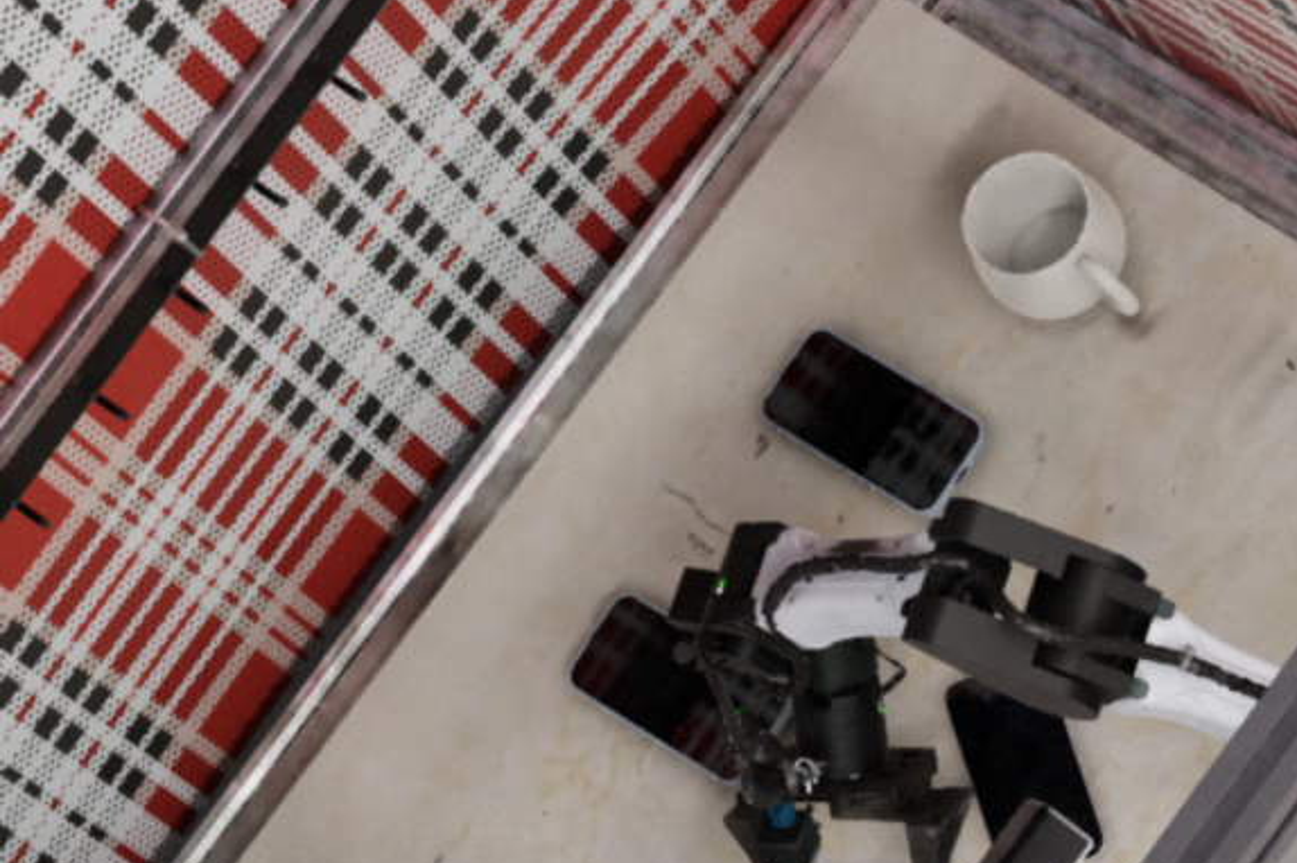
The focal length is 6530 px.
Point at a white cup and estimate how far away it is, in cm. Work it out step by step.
Pixel: (1078, 236)
Edges: (1028, 151), (1059, 318)
Size in pixels = sqrt((1059 - 1028)**2 + (318 - 151)**2) = 170 px
Actual size ~ 10.8 cm
Depth = focal length * actual size / size in pixels = 6530 * 10.8 / 170 = 414.8 cm
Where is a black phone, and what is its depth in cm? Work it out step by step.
Pixel: (882, 432)
Edges: (843, 465), (899, 375)
Size in pixels = sqrt((899 - 843)**2 + (465 - 375)**2) = 106 px
Actual size ~ 6.9 cm
Depth = focal length * actual size / size in pixels = 6530 * 6.9 / 106 = 425.1 cm
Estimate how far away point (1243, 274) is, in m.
4.179
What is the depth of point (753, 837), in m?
4.063
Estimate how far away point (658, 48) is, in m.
4.309
